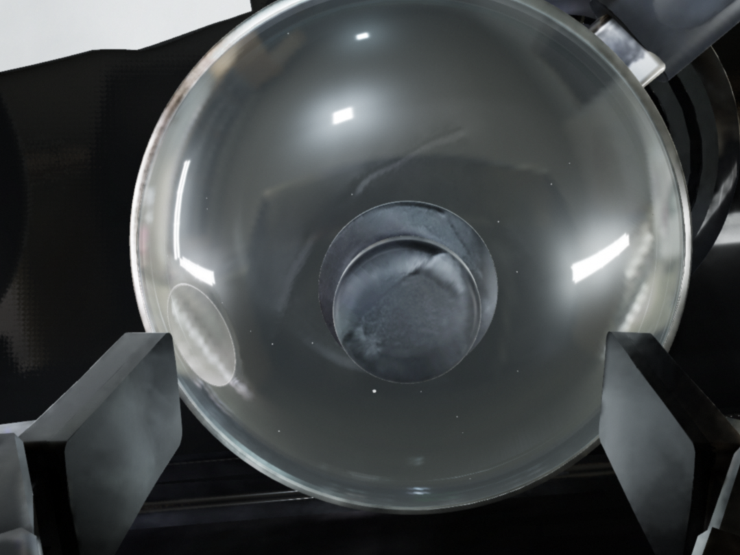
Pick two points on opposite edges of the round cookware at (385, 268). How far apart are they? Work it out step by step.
Actual size ≈ 19.0 cm
Edges: (243, 460), (573, 17)
Size in pixels = √((573 - 243)² + (460 - 17)²) = 552 px
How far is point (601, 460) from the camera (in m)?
0.34
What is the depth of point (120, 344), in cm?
10.5
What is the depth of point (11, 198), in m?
0.32
